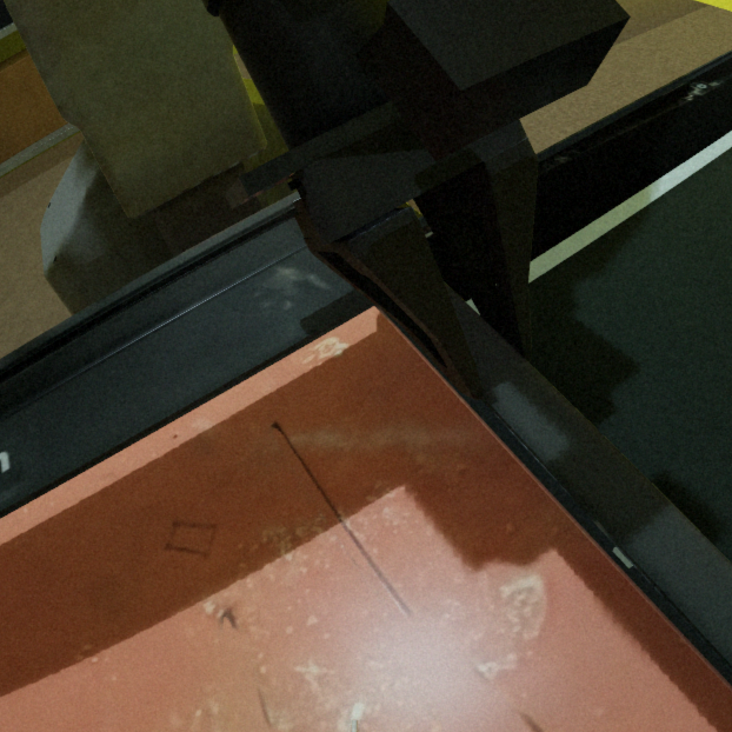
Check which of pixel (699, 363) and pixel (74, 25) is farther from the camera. Pixel (74, 25).
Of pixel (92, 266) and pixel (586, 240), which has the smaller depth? Pixel (586, 240).
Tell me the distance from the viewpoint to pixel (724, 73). Roughly 39.8 cm.
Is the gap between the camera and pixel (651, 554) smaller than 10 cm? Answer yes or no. No.
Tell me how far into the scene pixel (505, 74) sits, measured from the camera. Roughly 9.3 cm.
